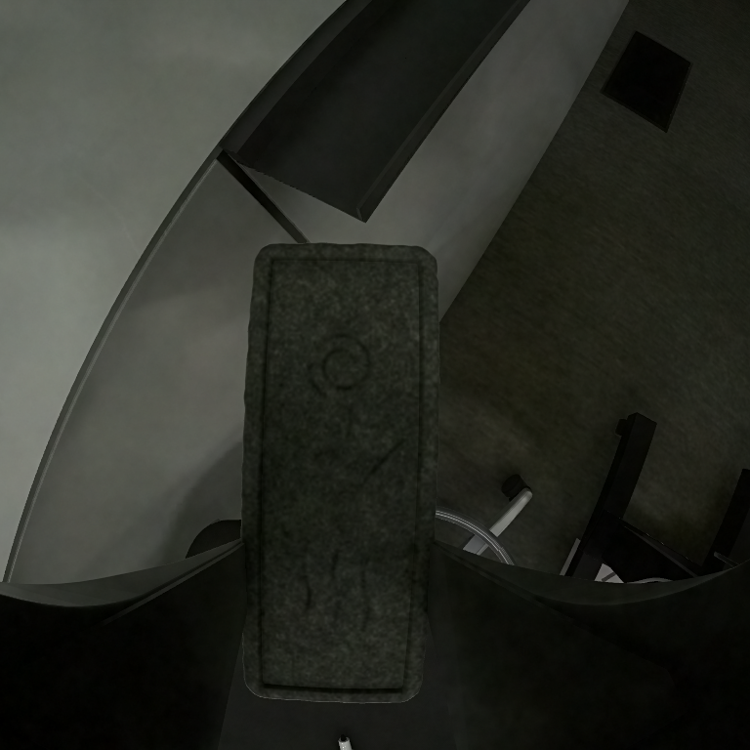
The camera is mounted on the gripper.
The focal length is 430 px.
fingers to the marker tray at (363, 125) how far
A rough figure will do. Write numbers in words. seven inches
